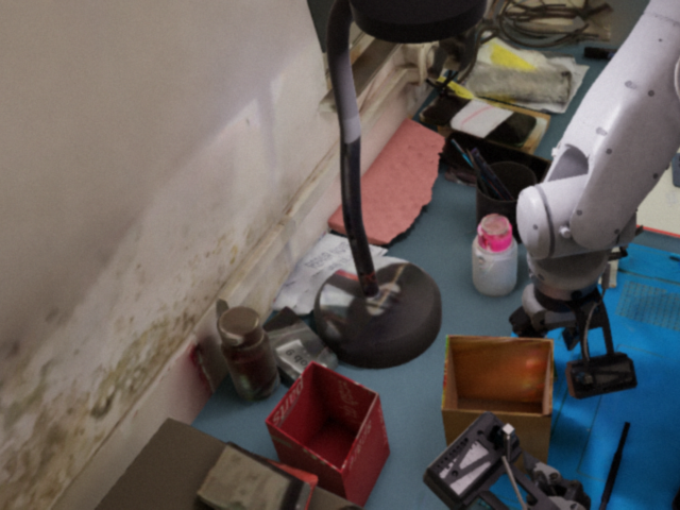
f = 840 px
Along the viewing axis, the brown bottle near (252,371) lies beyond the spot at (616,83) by 24.6 cm.
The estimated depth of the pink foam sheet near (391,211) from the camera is 123.8 cm.
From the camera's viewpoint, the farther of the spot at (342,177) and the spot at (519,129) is the spot at (519,129).
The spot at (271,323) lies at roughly 112.7 cm from the camera.
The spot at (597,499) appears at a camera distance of 91.8 cm.
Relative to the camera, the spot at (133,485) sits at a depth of 84.8 cm.
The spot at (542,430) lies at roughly 87.7 cm from the camera.
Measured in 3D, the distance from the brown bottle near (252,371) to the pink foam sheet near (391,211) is 35.0 cm.
